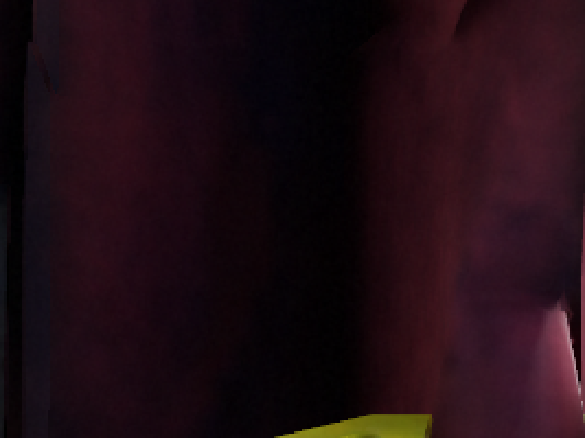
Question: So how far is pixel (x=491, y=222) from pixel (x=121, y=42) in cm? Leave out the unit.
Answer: 5.4

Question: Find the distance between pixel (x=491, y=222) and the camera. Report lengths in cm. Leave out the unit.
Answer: 9.2

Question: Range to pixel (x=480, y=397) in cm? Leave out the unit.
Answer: 7.3

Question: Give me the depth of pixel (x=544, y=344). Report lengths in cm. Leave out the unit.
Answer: 7.7

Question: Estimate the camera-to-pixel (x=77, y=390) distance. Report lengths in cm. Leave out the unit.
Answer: 11.3

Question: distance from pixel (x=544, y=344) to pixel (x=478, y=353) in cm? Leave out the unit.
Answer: 0.5

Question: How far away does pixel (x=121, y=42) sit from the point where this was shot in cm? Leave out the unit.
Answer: 12.3

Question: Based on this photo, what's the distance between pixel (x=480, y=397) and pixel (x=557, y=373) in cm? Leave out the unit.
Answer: 0.7

